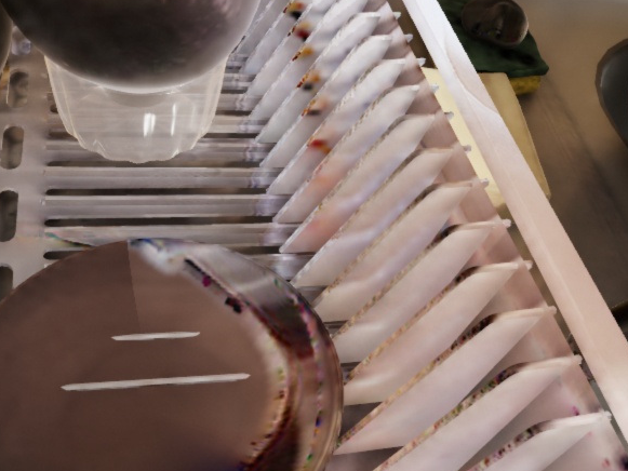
more distant of the point at x=592, y=28 / the clear cup at x=101, y=126: the point at x=592, y=28
range the dark oval disc at x=491, y=23 to the clear cup at x=101, y=126: 24.8 centimeters
the round brown container at x=21, y=409 distance from lens: 26.0 centimeters
nearer item, the point at x=194, y=42 vs the dark oval disc at x=491, y=23: the point at x=194, y=42
the point at x=332, y=50 compared to the point at x=569, y=295, nearer: the point at x=569, y=295
real distance the round brown container at x=21, y=409 to the point at x=194, y=42: 14.1 centimeters
